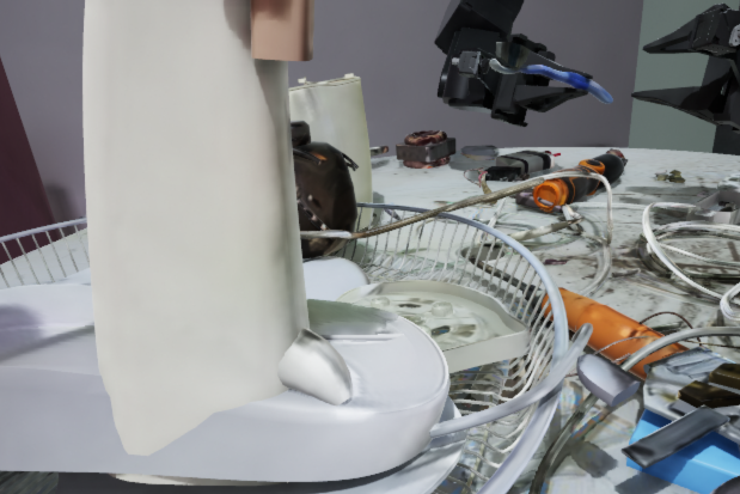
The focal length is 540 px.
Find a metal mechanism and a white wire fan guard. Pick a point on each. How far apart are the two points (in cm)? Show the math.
Metal mechanism: at (717, 396), depth: about 25.2 cm
White wire fan guard: at (546, 394), depth: about 21.2 cm
Offset in the image plane: about 9.5 cm
Depth offset = 25.2 - 21.2 = 4.0 cm
Total distance = sqrt(offset in the image plane^2 + depth offset^2) = sqrt(9.5^2 + 4.0^2) = 10.3 cm
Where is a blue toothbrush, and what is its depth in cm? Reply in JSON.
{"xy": [503, 52], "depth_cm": 52.5}
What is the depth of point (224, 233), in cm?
16.9
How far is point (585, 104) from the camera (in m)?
1.93
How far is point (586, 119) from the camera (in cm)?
194.8
